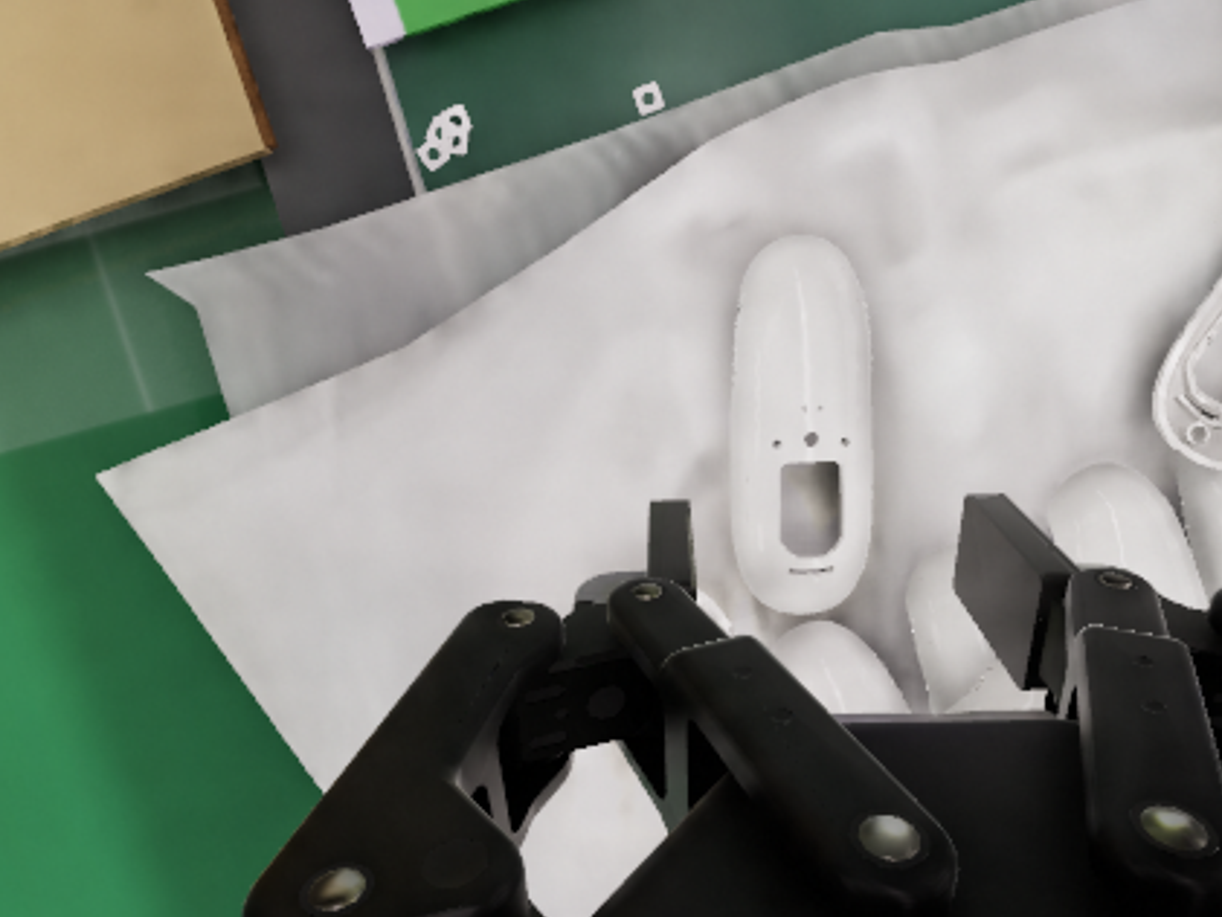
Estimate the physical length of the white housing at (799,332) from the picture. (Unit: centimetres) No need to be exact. I make the white housing at (799,332) about 10 cm.
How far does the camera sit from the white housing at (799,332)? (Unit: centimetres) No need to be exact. Roughly 20 cm from the viewpoint.
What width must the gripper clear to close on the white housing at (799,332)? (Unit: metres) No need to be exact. Around 0.04 m, I'd say.
